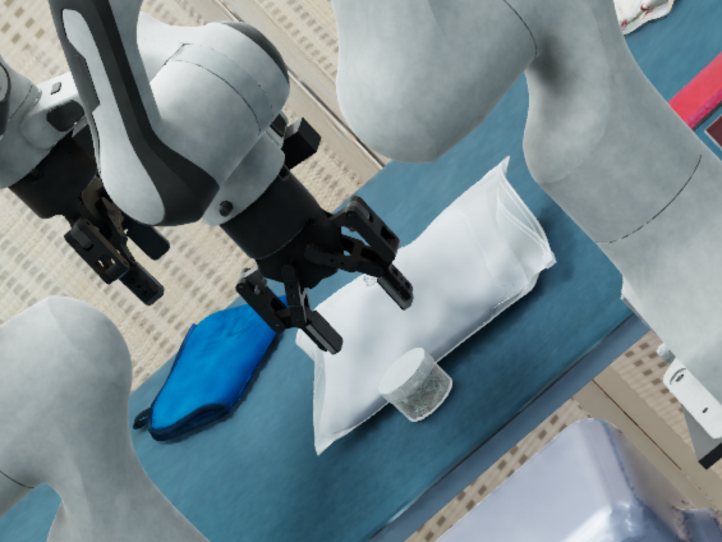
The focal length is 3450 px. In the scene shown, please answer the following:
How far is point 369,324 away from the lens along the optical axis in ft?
9.92

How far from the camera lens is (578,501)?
8.442 feet

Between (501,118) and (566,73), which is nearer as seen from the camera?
(566,73)

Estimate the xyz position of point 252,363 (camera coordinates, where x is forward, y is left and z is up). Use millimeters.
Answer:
(3342, 105, -90)

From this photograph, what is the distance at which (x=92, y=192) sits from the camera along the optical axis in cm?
305.5

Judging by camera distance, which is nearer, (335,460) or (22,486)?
(22,486)

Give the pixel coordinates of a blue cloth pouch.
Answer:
[224, 361]

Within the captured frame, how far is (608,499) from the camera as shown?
8.347 ft

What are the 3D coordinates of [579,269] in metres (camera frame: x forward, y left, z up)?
(2.958, -0.187, 0.002)

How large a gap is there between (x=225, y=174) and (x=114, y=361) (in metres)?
0.22

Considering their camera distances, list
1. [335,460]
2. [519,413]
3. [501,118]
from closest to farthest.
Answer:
[519,413] → [335,460] → [501,118]

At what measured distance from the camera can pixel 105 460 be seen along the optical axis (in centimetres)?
261.6

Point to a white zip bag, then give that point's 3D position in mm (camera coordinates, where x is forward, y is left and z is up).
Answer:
[505, 252], at (2987, -125, 16)

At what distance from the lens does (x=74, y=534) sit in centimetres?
263.3

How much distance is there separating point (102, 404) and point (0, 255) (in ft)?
3.34

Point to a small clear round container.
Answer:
(433,389)

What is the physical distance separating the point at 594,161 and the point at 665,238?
0.266 feet

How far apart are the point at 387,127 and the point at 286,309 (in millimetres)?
517

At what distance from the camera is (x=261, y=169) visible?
285.0cm

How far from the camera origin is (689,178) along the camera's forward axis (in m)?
2.54
